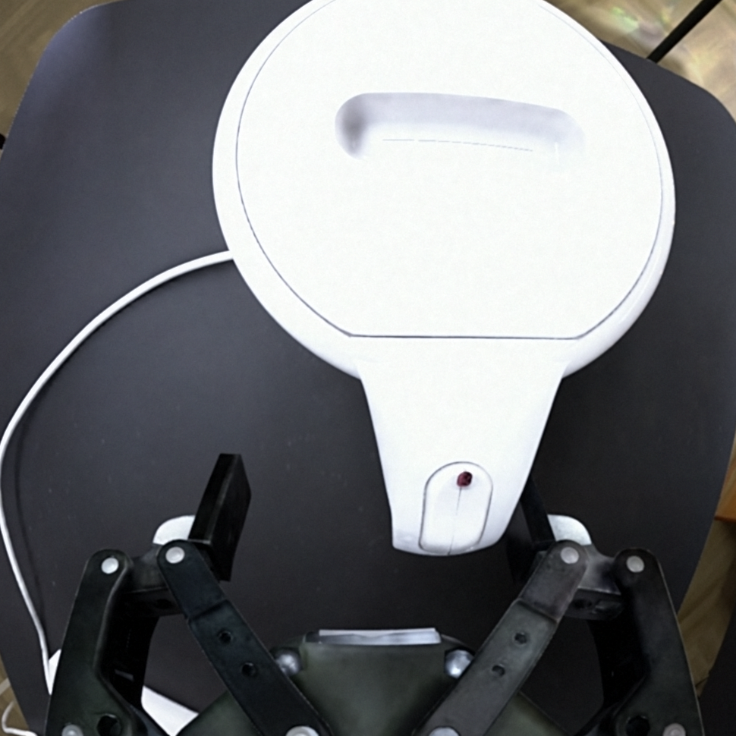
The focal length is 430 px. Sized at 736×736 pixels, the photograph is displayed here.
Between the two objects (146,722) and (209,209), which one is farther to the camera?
(209,209)

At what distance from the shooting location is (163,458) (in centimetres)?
27.3

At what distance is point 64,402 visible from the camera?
0.896 feet

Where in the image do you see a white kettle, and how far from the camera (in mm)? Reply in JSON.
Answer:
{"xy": [443, 253], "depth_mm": 87}

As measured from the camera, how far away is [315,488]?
272mm

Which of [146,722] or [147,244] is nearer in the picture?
[146,722]

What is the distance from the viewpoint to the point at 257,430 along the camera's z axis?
0.271 m

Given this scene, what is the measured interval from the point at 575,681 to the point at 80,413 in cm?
47.1

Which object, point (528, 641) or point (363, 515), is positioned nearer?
point (528, 641)

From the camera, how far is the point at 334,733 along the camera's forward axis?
6.1 cm

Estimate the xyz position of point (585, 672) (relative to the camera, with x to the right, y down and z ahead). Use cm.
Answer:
(19.1, 27.1, 27.7)

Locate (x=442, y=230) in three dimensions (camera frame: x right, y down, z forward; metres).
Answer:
(0.016, -0.029, 0.087)

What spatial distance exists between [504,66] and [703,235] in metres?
0.296

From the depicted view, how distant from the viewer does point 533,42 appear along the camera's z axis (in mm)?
82

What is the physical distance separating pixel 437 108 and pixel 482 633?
13.07 inches

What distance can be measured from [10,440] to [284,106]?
1.210ft

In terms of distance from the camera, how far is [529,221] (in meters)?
0.086

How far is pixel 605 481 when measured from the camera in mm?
268

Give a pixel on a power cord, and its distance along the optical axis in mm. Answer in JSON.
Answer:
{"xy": [31, 394], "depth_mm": 262}
